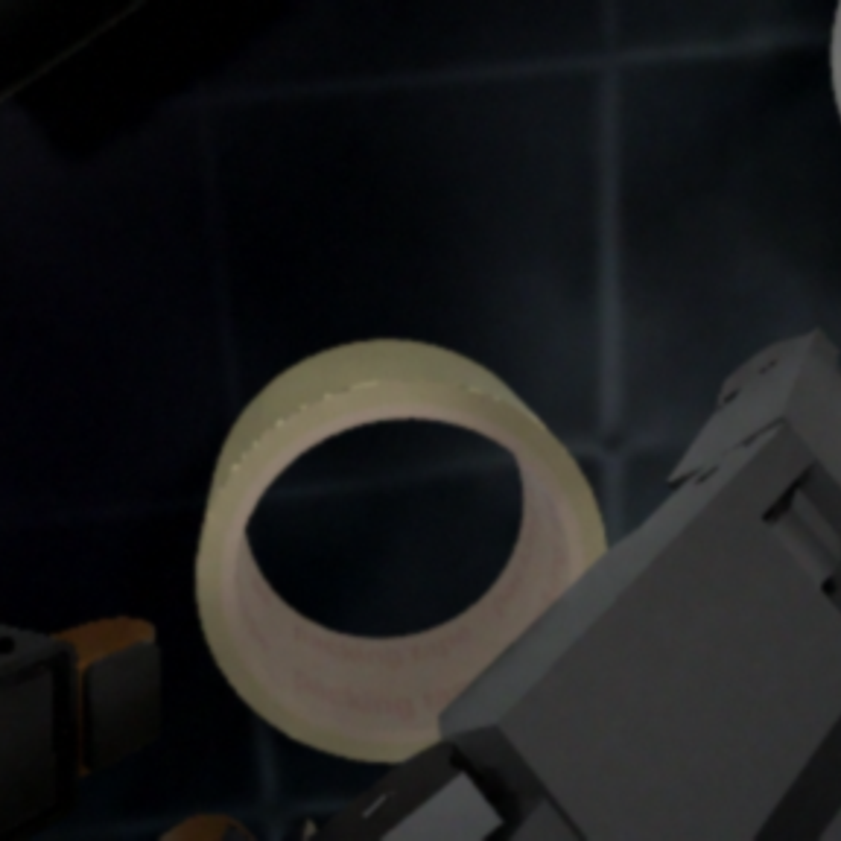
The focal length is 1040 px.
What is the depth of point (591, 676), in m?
0.099
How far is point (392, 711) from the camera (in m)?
0.254
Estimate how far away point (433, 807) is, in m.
0.087
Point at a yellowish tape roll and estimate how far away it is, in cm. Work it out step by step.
Pixel: (337, 389)
Edges: (239, 692), (508, 385)
Apparent size = sqrt((508 - 239)**2 + (692 - 385)**2) = 408 px
Physical size ~ 9.3 cm
Distance = focal length * physical size / apparent size = 1040 * 9.3 / 408 = 23.7 cm
